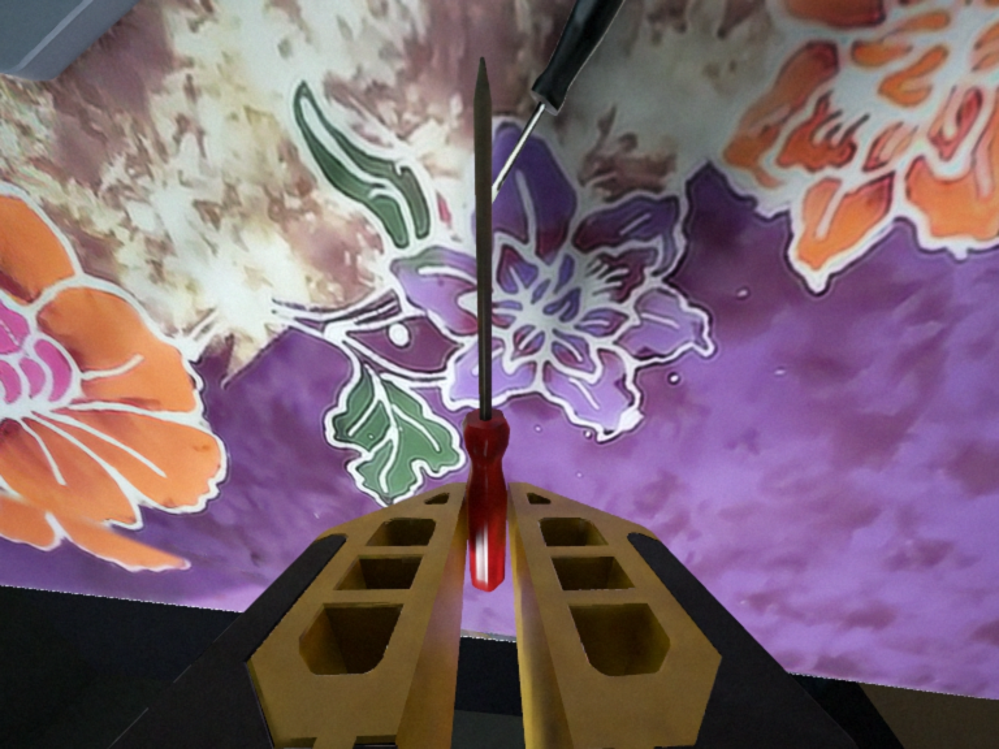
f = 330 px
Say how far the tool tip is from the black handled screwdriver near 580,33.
115mm
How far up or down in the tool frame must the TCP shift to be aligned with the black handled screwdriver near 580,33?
up: 108mm
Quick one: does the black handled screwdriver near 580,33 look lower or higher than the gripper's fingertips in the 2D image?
higher
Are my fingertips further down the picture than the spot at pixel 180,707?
no
